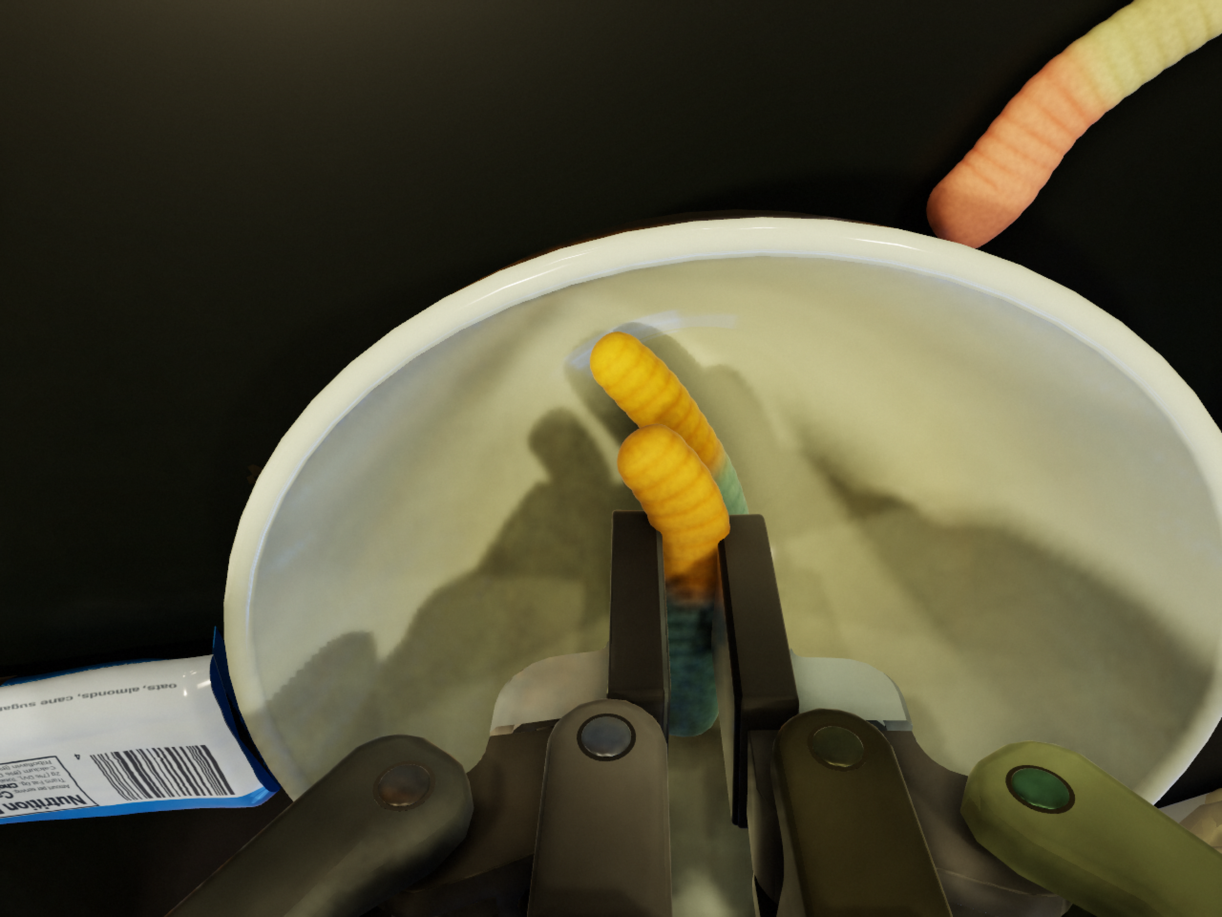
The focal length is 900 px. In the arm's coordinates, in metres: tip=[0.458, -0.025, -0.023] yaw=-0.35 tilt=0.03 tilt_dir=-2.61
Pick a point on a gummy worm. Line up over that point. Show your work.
Gummy worm: pixel (1074, 85)
Where the gripper would land: (674, 456)
Error right in the image ≈ 0.051 m
Error up in the image ≈ 0.061 m
Image right, in the arm's axes = (cos(yaw), sin(yaw)) = (cos(-0.35), sin(-0.35)) = (0.939, -0.343)
Image up, in the arm's axes = (-sin(yaw), cos(yaw)) = (0.343, 0.939)
Move = error right · image right + error up · image up = 0.051 · (0.939, -0.343) + 0.061 · (0.343, 0.939) = (0.069, 0.040) m
New position = tip + move = (0.458, -0.025) + (0.069, 0.040) = (0.527, 0.015) m
Distance to move = √(0.069² + 0.040²) = 0.080 m
Lined up before the move (within 0.02 m)? 0.080 ≥ 0.02, so no
